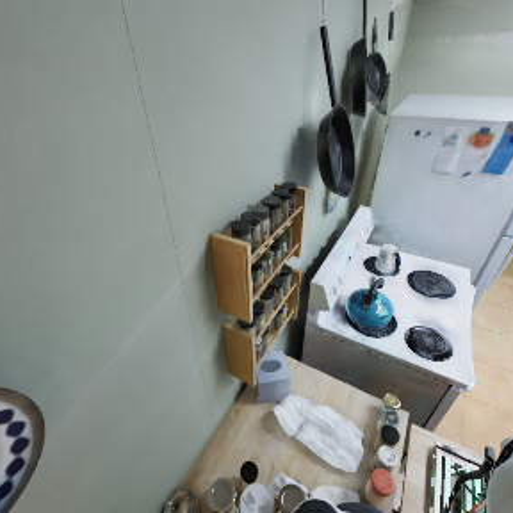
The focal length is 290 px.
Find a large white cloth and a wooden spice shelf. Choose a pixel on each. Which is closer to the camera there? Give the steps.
Large white cloth: pixel (319, 428), depth ≈ 94.1 cm
Wooden spice shelf: pixel (241, 298), depth ≈ 69.0 cm
Compare the depths: 69.0 < 94.1
Closer: wooden spice shelf
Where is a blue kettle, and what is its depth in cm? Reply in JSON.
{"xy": [355, 301], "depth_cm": 128.9}
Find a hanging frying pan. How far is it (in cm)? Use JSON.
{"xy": [337, 180], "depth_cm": 99.7}
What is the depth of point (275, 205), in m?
0.70
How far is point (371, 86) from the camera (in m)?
1.37
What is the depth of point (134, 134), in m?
0.41
